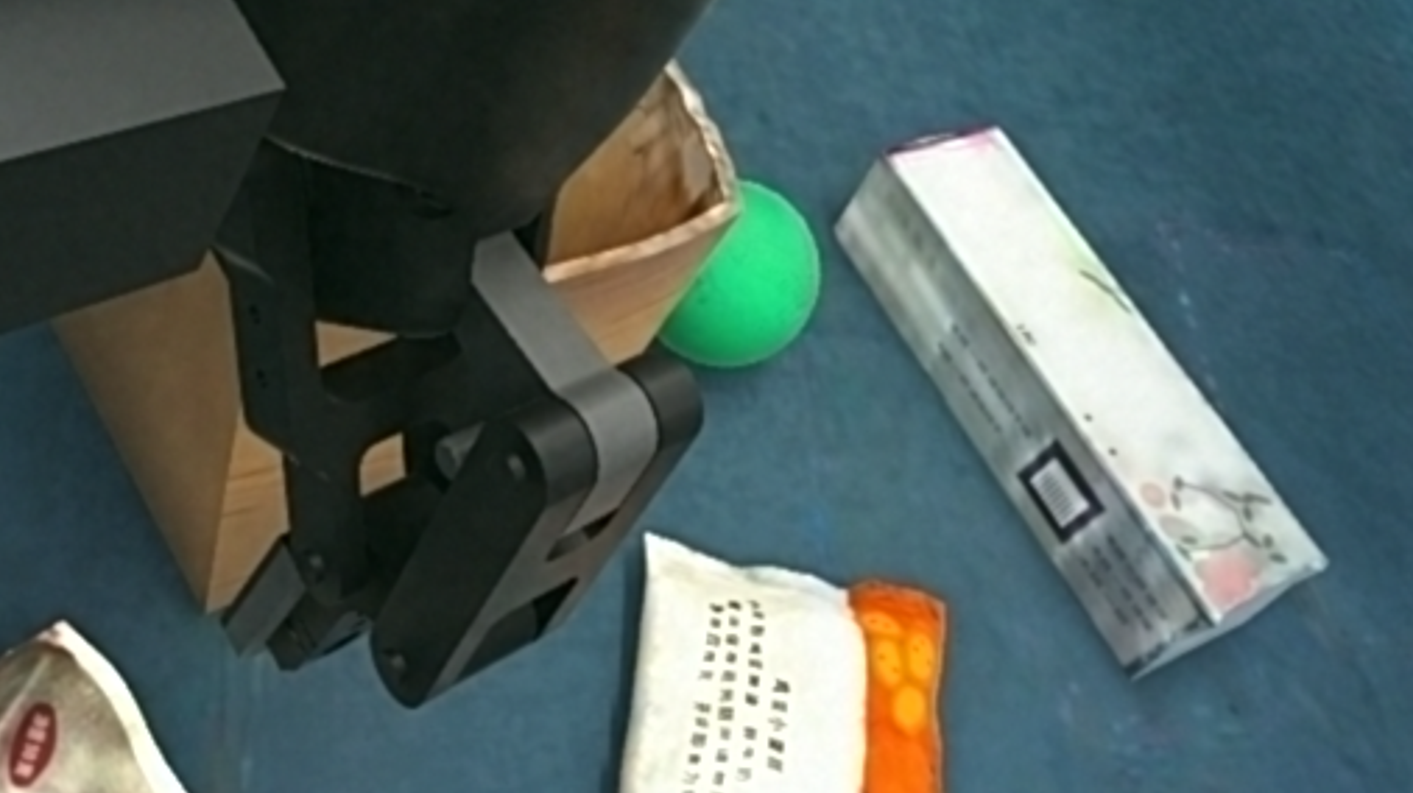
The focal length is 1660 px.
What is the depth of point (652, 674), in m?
0.474
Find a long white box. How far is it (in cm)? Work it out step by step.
Position in the image: (1009, 286)
Endpoints: (909, 142), (1233, 628)
Span in pixels = sqrt((1233 - 909)^2 + (628 - 142)^2) = 584 px
Real span ≈ 19.6 cm
Depth = focal length * real span / span in pixels = 1660 * 19.6 / 584 = 55.7 cm
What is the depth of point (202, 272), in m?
0.362
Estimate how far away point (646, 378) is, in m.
0.190
